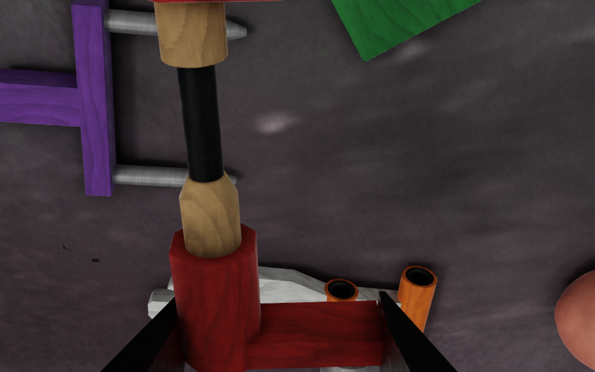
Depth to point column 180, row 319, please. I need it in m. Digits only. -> 0.137
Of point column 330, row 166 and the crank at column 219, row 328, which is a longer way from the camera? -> point column 330, row 166
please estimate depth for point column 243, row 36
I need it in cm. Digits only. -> 19.9
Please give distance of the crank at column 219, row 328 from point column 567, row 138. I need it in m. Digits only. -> 0.155
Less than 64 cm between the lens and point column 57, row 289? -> yep
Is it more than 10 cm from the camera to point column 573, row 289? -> yep
